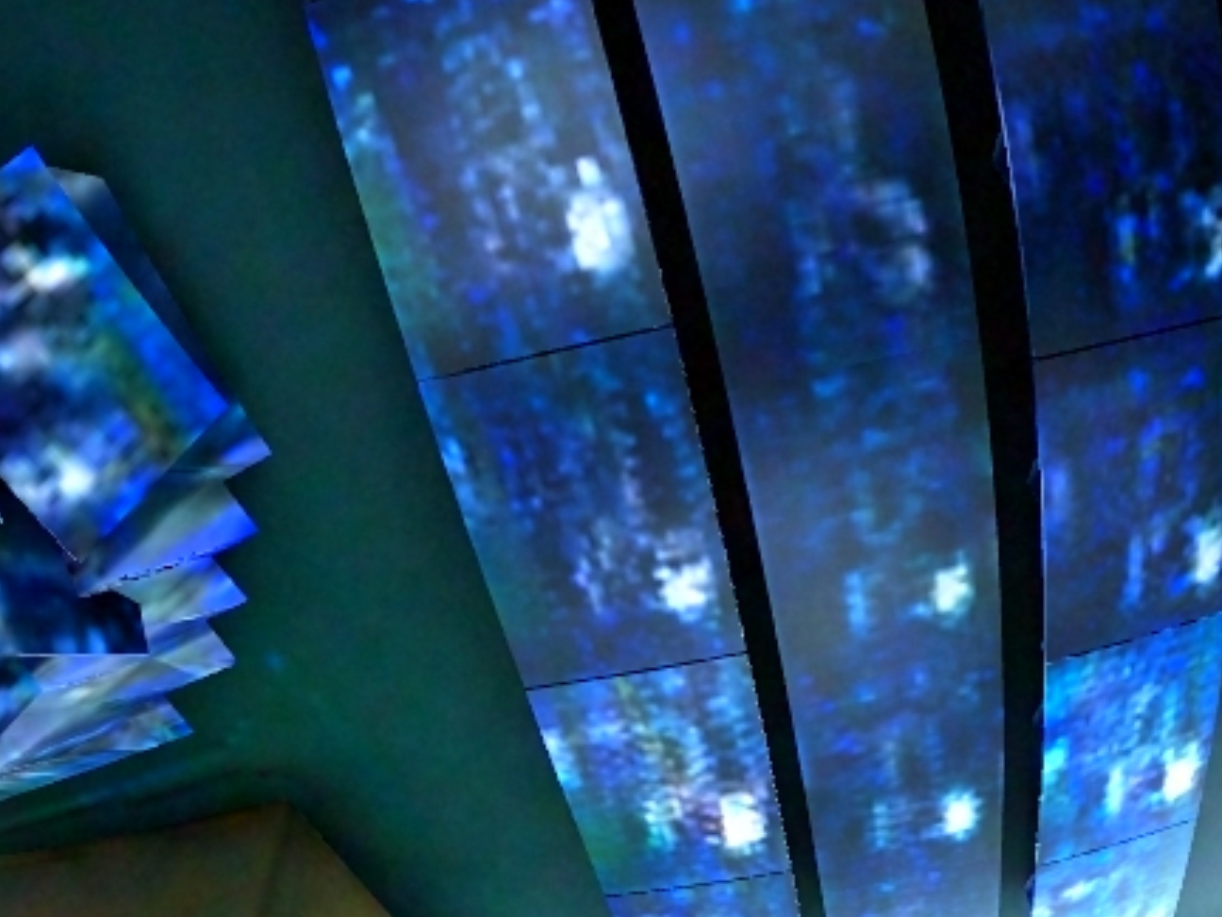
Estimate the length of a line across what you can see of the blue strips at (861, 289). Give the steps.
True span ≈ 2.7 cm
Edge pixels: (713, 324), (970, 265)
Span in pixels = sqrt((970 - 713)^2 + (324 - 265)^2) = 264 px
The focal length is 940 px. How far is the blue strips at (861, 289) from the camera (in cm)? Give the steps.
Distance = focal length * true span / span in pixels = 940 * 2.7 / 264 = 9.6 cm
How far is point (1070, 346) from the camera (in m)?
0.09
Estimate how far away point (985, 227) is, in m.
0.10
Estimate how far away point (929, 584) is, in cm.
10.2
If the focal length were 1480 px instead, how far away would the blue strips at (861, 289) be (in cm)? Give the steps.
Distance = focal length * true span / span in pixels = 1480 * 2.7 / 264 = 15.1 cm
